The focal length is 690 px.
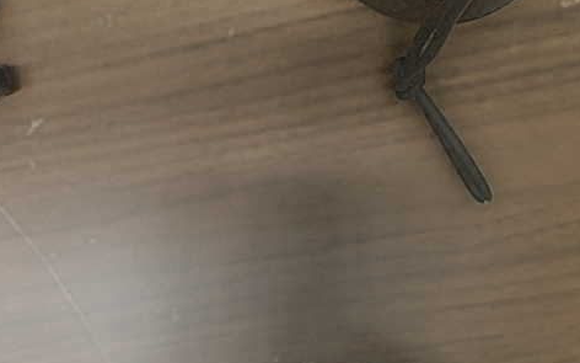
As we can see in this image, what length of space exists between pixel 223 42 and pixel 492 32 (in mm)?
86

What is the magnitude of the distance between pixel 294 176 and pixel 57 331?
8.8cm

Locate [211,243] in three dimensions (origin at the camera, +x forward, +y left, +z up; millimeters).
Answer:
(214, 25, -19)

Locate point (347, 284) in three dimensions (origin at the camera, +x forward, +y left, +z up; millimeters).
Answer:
(218, -17, -32)

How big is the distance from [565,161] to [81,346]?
0.530 feet

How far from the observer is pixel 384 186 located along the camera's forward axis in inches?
8.66

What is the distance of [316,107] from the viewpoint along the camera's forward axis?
0.22m

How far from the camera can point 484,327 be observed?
0.22 m

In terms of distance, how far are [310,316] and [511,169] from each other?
78 millimetres

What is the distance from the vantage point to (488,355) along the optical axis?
8.70 inches

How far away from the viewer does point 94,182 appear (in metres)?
0.21

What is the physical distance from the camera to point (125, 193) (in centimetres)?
21.3

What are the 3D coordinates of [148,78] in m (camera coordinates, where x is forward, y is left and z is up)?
(0.214, 0.045, 0.033)

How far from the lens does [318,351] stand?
8.52 inches

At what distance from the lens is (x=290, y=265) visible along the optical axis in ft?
0.71

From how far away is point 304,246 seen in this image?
21.7 centimetres
